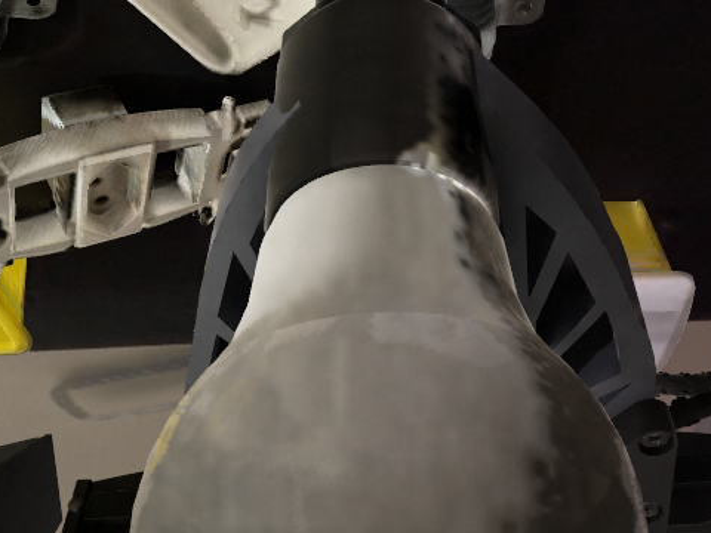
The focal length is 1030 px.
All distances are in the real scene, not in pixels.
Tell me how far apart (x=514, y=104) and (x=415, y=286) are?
4.6cm

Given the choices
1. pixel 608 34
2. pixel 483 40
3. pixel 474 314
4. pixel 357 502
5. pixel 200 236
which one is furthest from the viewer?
pixel 200 236

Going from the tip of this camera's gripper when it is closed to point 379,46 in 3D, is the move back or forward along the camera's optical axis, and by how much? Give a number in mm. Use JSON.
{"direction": "forward", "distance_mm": 23}

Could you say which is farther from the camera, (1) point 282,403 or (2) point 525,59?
(2) point 525,59

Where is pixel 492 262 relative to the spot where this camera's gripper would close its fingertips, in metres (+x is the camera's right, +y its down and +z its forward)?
(0.012, -0.031, 0.006)

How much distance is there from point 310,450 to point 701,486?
130 mm

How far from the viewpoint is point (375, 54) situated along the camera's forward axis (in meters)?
0.14

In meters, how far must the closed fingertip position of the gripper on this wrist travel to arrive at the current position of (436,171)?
0.04

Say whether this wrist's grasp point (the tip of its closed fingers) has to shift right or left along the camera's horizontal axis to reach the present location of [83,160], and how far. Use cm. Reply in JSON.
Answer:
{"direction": "left", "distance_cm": 8.6}

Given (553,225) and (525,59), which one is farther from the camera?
(525,59)

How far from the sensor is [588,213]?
15.3 centimetres

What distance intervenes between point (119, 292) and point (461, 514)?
13.98 inches

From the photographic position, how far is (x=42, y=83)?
1.104 feet

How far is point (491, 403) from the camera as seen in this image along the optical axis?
100mm

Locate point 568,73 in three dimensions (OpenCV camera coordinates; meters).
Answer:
(0.069, -0.063, 0.332)

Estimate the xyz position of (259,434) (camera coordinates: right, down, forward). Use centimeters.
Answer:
(-0.9, 1.6, 9.9)

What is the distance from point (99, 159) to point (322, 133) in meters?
0.19

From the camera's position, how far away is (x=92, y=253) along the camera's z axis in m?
0.41

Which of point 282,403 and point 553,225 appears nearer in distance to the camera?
point 282,403

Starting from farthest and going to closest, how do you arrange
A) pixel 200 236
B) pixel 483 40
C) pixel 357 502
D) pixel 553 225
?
pixel 200 236 → pixel 483 40 → pixel 553 225 → pixel 357 502

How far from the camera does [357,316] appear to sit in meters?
0.11

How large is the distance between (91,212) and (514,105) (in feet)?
0.73

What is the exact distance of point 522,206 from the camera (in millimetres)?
150

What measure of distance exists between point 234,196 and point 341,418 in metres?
0.06

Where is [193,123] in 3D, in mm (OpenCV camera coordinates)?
(-51, -45, 328)

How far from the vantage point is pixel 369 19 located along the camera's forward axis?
150 millimetres

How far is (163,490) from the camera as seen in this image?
0.10 meters
